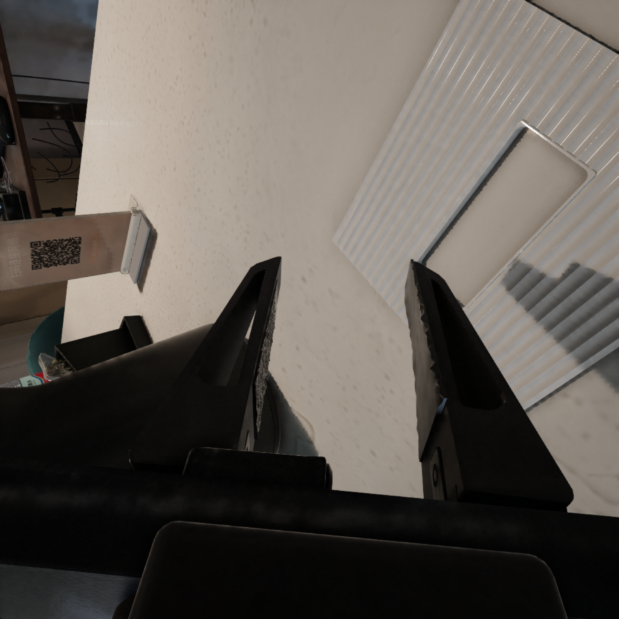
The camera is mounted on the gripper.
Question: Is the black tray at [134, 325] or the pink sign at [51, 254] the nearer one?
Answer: The pink sign

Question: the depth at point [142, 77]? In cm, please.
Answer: 35.3 centimetres

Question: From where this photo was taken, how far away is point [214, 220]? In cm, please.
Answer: 32.1 centimetres

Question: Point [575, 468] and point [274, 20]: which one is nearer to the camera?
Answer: Point [575, 468]

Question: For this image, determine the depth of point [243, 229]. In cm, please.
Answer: 29.5 centimetres

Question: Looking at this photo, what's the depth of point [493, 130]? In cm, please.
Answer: 15.1 centimetres

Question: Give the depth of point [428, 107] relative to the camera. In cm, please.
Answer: 16.8 centimetres

